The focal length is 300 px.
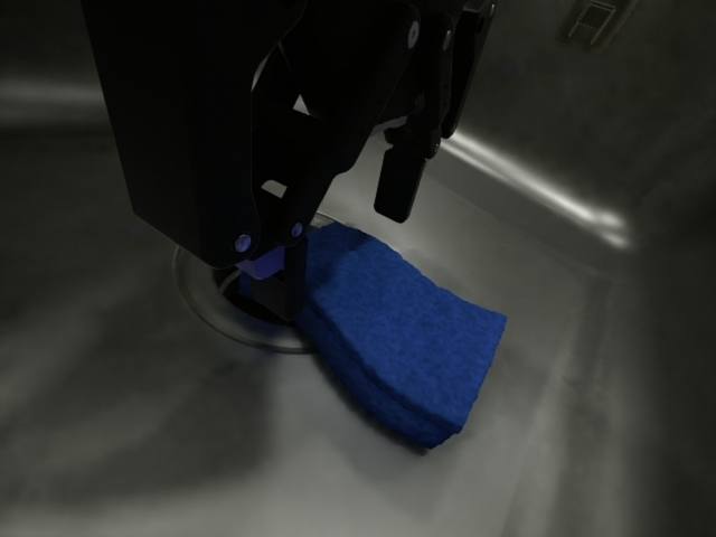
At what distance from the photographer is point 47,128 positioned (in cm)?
17.2

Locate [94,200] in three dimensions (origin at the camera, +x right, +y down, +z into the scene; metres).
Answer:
(-0.136, -0.035, 0.153)

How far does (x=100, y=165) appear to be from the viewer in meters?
0.170

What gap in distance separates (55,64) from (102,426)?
0.223m

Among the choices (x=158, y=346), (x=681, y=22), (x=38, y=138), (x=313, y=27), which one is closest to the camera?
(x=313, y=27)

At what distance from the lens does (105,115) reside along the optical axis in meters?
0.196

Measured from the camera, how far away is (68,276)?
0.121 meters

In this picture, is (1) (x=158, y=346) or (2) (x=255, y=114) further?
(1) (x=158, y=346)

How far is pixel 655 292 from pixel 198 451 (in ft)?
1.001

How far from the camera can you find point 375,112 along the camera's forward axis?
7.8 centimetres

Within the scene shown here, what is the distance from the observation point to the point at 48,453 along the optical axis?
82 millimetres

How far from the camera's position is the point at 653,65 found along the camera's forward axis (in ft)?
0.970

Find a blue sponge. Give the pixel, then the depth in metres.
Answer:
(388, 364), 0.107 metres

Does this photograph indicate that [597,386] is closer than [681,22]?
Yes

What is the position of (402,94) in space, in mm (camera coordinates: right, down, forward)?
(15, -57, 97)

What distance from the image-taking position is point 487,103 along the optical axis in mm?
394

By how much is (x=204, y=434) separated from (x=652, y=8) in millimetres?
491

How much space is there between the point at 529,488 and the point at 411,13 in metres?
0.154
